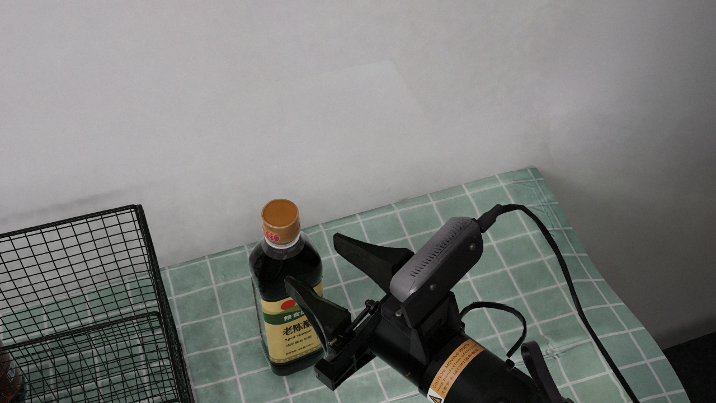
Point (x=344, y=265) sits 977 millimetres from the camera.
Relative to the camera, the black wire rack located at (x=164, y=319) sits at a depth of 708 millimetres.
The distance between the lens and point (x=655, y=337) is 1689 millimetres.
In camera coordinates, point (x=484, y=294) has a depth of 952 millimetres.
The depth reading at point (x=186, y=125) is 821 millimetres.
